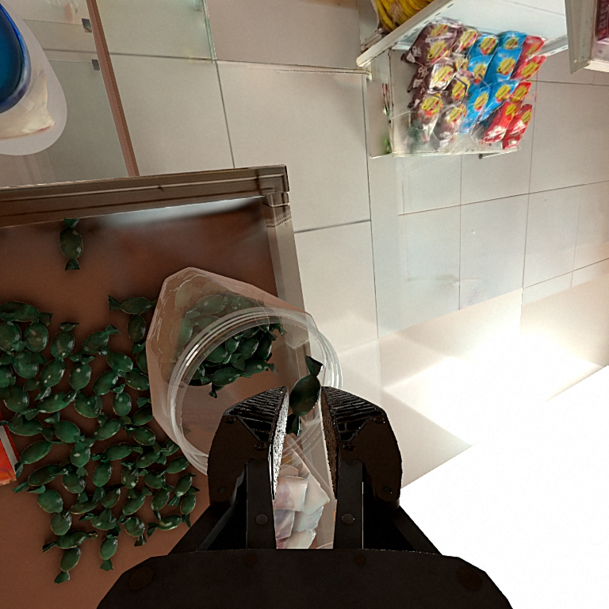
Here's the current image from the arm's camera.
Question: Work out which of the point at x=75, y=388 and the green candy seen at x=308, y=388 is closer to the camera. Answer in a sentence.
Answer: The green candy seen at x=308, y=388 is nearer.

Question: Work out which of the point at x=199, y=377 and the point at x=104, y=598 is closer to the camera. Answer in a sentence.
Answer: The point at x=104, y=598 is nearer.

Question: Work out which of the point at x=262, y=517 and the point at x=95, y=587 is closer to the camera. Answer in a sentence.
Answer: The point at x=262, y=517 is nearer.

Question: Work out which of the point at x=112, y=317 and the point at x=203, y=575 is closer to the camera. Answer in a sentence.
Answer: The point at x=203, y=575 is nearer.

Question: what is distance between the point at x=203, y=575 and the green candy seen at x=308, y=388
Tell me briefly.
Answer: Best guess: 12.7 centimeters.

